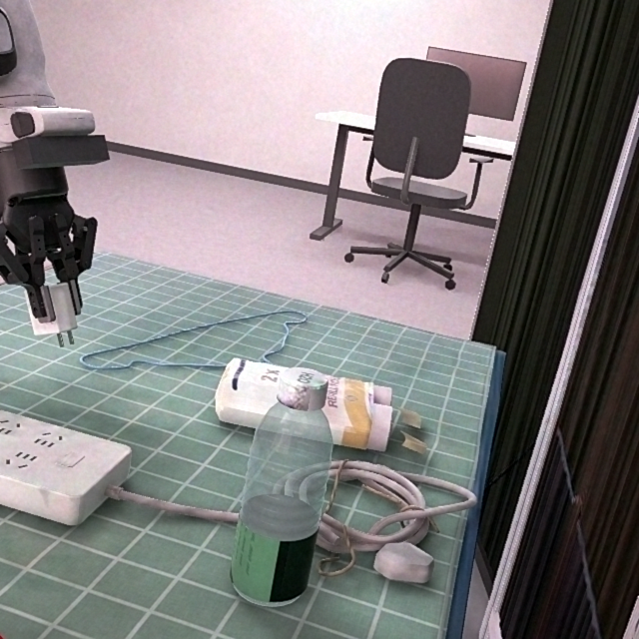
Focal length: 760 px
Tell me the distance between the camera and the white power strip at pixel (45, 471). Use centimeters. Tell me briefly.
Estimated at 59.4 cm.
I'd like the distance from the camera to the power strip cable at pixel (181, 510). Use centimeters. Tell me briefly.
It's about 61.3 cm away.
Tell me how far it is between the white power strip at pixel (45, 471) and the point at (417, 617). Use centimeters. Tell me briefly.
It comes to 30.5 cm.
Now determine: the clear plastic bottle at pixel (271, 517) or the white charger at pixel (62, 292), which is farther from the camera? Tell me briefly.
The white charger lies farther out.
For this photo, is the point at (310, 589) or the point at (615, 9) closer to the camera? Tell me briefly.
The point at (310, 589), it seems.
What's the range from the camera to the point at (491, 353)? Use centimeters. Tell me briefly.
Roughly 112.4 cm from the viewpoint.
